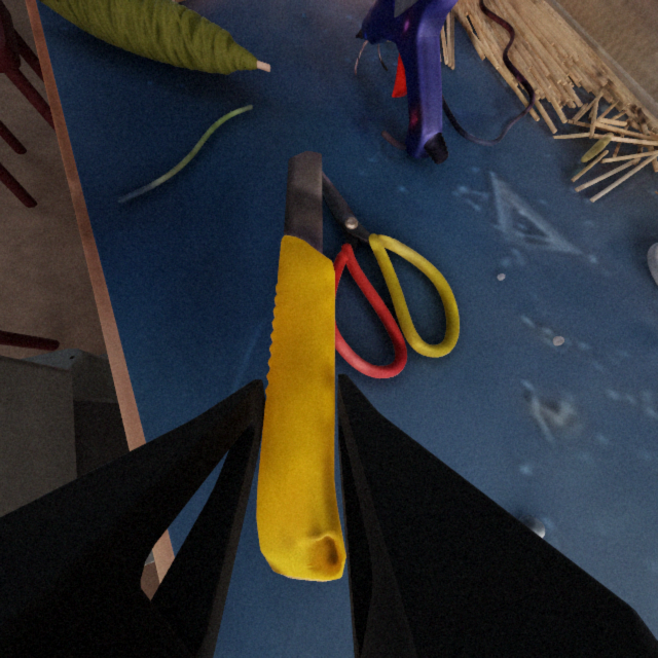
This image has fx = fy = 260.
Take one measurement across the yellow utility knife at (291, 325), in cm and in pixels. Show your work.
Real span ≈ 16.0 cm
Endpoints: (286, 177), (302, 579)
Span in the image = √((302 - 286)² + (579 - 177)²) = 402 px
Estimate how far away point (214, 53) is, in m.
0.190
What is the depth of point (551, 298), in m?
0.200
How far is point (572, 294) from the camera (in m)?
0.205
